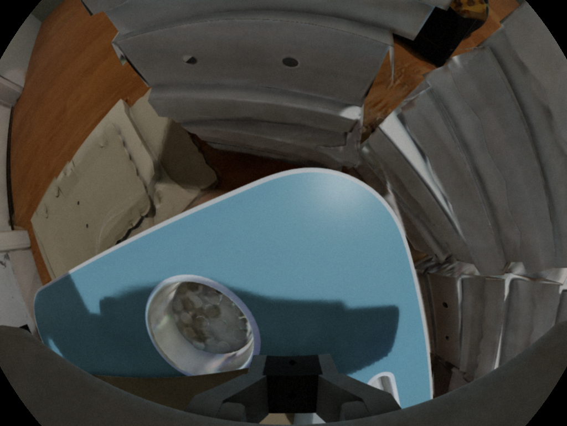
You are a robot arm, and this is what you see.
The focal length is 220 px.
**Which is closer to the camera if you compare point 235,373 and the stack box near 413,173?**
Point 235,373

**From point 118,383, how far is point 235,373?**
~12.3 centimetres

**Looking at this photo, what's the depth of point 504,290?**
~16.1 centimetres

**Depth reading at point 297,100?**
~16.3 centimetres

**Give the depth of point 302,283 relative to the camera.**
~12.0 centimetres

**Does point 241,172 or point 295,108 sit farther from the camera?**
Point 241,172

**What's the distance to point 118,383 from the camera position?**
~11.5 centimetres

